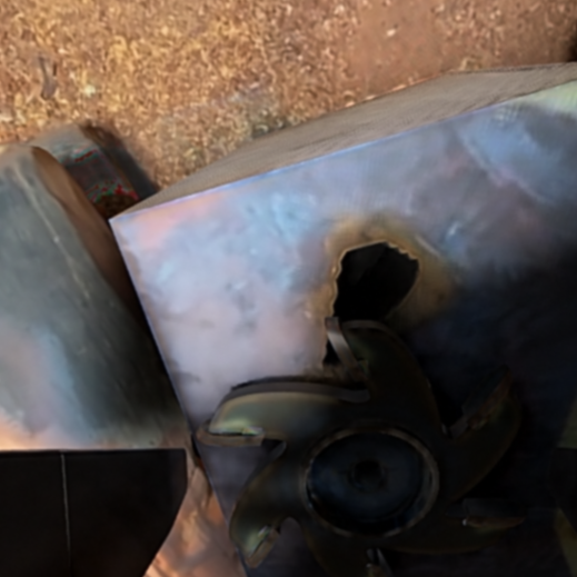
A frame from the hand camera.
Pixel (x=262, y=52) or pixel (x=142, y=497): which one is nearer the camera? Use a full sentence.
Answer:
Comparing how far pixel (x=262, y=52) and pixel (x=142, y=497) are from the camera, the nearer is pixel (x=142, y=497).
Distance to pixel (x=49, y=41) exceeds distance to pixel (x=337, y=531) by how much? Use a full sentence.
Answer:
The offset in depth of pixel (x=49, y=41) relative to pixel (x=337, y=531) is 190mm.
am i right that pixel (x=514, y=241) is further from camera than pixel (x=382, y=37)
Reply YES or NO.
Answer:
NO.
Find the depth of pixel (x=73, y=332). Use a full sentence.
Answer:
In camera coordinates, pixel (x=73, y=332) has a depth of 218mm.
